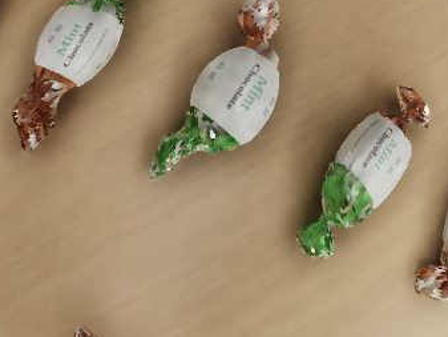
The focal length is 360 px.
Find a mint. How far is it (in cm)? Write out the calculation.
Location: (217, 92)
Endpoints: (198, 79), (266, 120)
Size in pixels = √((266 - 198)² + (120 - 79)²) = 79 px
Actual size ≈ 2.1 cm
Depth = focal length × actual size / size in pixels = 360 × 2.1 / 79 = 9.6 cm
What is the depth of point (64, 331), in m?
0.099
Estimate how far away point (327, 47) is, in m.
0.101
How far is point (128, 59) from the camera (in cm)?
10.1
